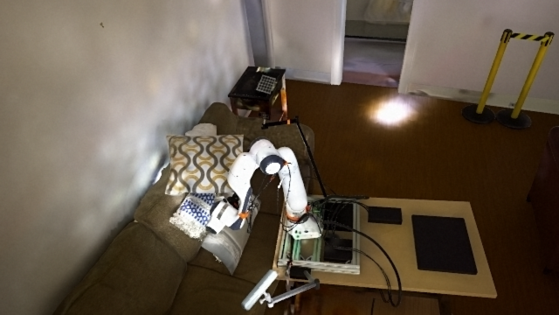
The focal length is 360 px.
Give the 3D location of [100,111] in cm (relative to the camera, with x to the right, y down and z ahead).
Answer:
(-100.2, -25.7, 202.1)

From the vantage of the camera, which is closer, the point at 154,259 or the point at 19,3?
the point at 19,3

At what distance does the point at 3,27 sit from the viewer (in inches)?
57.50

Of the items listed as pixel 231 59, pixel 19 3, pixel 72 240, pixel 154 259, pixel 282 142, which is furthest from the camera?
pixel 231 59

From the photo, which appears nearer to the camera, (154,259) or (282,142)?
(154,259)

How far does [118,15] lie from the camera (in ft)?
6.680

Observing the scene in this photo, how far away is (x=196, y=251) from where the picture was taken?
246.2 centimetres

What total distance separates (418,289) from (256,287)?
3.329 feet

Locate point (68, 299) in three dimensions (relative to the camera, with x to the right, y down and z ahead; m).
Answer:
(-1.077, 0.725, 1.840)

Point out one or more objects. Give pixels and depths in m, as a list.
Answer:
- grey spotted rectangular sheet (267, 84): 3.556 m

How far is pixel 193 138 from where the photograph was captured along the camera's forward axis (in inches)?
88.72

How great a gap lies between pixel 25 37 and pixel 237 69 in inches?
88.91

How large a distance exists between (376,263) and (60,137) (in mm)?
1768

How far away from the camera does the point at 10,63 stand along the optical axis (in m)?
1.505

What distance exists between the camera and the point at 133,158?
2345mm

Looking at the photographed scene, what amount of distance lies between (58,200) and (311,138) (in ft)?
5.869

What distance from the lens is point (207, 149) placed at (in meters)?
2.193

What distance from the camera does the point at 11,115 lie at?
1545 millimetres
